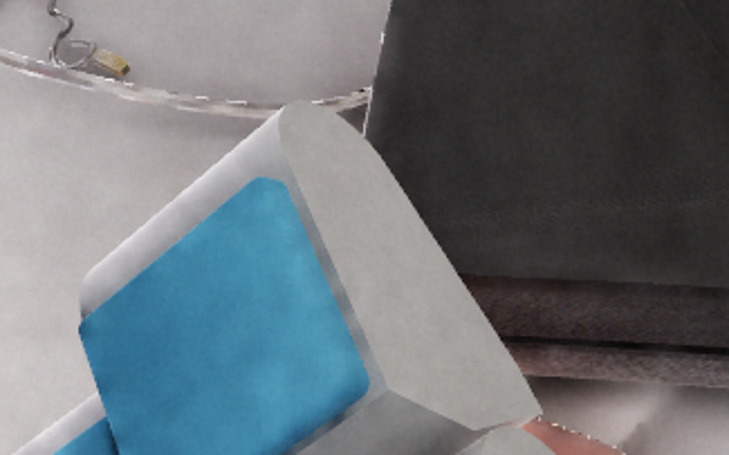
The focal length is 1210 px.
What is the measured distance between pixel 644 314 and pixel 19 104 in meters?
0.172

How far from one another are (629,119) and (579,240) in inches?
1.23

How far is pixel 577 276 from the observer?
22.7cm

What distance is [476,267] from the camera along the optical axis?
0.231 meters

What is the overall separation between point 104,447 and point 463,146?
148 mm

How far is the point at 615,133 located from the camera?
0.242 metres

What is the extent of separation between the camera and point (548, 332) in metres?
0.243

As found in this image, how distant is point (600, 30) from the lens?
0.257m

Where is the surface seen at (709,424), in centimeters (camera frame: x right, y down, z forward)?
(7.3, 4.2, 24.8)

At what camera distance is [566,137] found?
0.243 meters

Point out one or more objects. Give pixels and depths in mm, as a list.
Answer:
- black square case (620, 137): 242 mm

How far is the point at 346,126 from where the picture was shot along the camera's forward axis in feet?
0.335

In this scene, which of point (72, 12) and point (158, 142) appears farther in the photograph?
point (72, 12)

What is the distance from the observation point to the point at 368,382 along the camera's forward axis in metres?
0.085

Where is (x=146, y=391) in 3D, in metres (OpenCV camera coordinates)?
(-0.016, 0.012, 0.094)

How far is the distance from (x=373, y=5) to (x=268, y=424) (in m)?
0.247

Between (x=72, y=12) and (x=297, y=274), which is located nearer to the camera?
(x=297, y=274)
